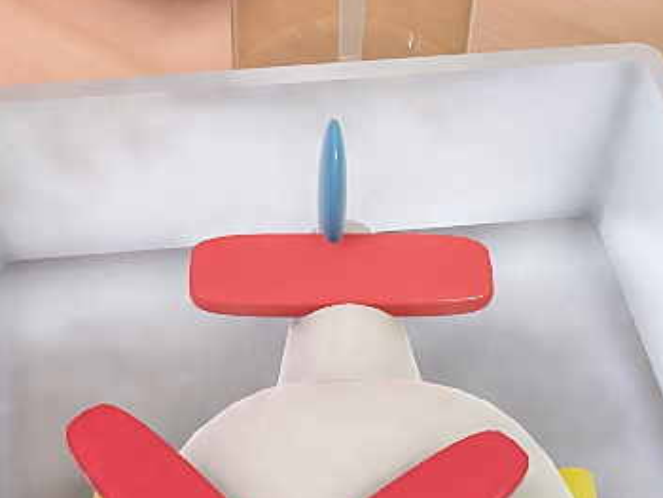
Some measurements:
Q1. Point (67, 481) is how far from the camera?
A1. 20.7cm

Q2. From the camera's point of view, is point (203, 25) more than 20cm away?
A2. yes

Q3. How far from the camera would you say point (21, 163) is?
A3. 22.5cm

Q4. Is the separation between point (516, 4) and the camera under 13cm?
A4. no

